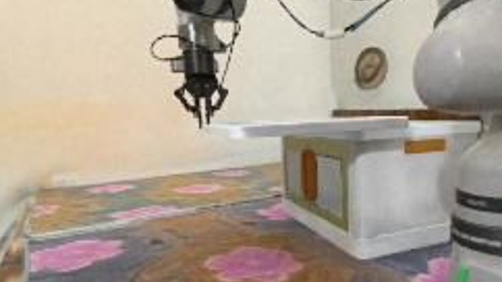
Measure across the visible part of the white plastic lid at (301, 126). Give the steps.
Actual span ≈ 48.5 cm
Opposite edges: (197, 132), (408, 121)
Span in pixels = √((408 − 197)² + (132 − 121)²) = 211 px
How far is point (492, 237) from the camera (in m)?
0.434
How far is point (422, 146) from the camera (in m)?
0.783
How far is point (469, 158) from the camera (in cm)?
45.8
